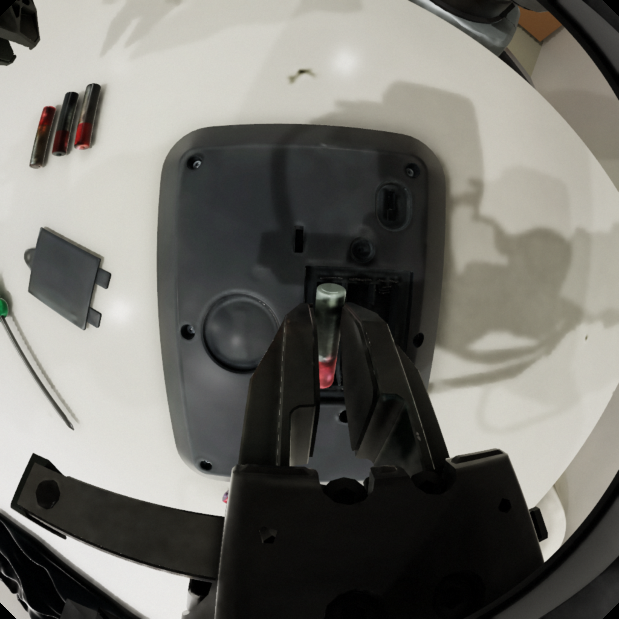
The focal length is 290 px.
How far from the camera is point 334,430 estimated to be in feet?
0.424

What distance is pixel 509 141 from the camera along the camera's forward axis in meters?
0.125

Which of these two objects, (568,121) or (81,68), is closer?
(81,68)

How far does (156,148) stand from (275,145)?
0.071 metres

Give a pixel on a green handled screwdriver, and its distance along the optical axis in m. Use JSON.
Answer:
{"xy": [3, 311], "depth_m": 0.127}

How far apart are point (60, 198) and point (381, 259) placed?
18.8cm

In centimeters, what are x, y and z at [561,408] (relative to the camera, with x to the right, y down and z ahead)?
(19.6, 7.7, 16.0)

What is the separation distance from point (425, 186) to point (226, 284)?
9.3cm

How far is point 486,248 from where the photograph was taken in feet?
0.450

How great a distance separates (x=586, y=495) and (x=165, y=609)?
545 mm

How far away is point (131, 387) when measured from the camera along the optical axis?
0.482ft

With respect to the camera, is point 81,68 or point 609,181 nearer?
point 81,68

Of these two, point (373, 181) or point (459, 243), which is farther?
point (459, 243)

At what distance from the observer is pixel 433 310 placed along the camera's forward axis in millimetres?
127

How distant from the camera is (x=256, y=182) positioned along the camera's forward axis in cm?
10.9

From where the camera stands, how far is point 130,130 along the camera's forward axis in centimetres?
12.0

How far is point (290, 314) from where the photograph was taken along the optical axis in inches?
3.41

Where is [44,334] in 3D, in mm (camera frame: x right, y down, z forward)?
(-178, 17, 140)

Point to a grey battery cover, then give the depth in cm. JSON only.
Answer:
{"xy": [69, 270], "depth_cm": 13.0}
